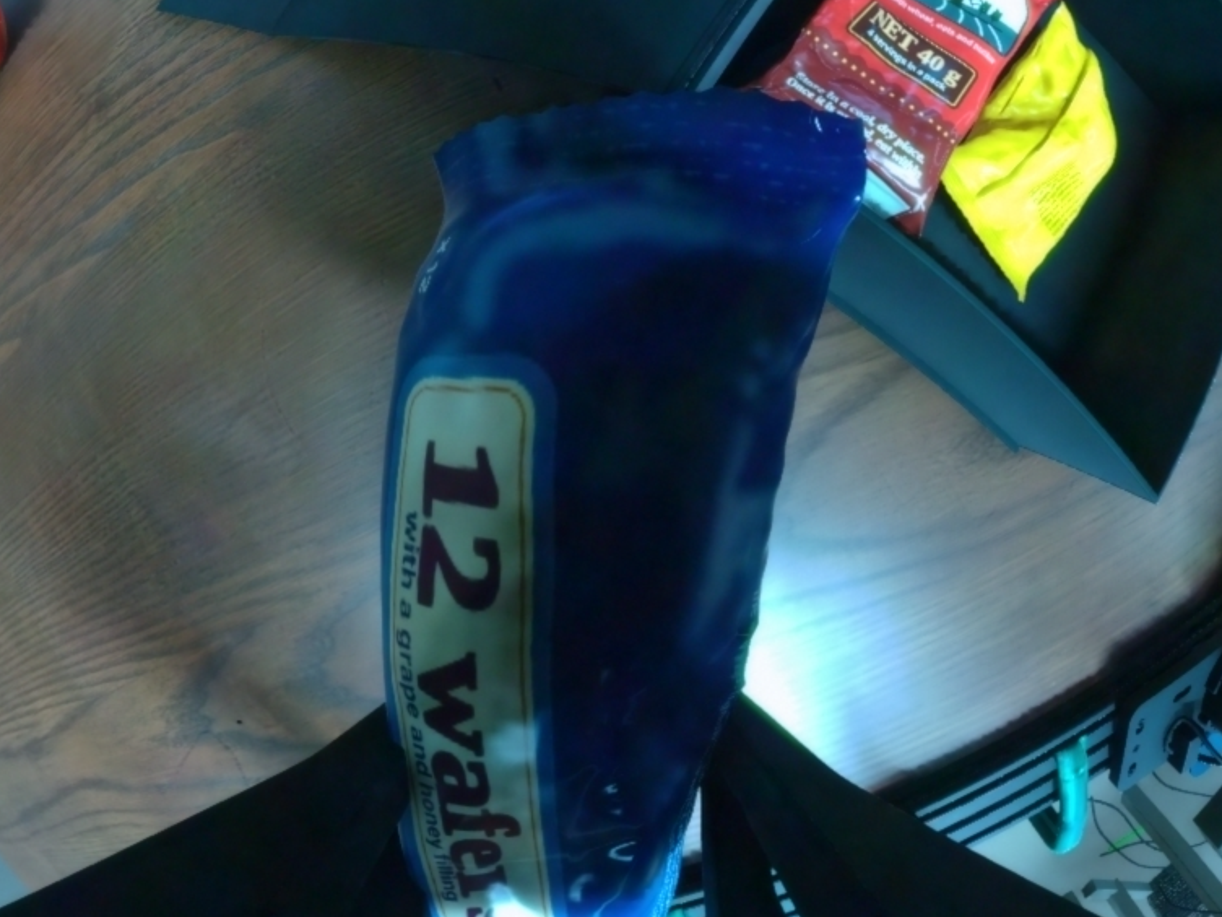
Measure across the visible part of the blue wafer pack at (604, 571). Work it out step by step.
Real span ≈ 4.3 cm
Endpoints: (380, 518), (760, 609)
Apparent span = sqrt((760 - 380)^2 + (609 - 518)^2) = 391 px
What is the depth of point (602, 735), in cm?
6.5
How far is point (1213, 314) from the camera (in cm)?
12.4
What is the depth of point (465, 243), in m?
0.056
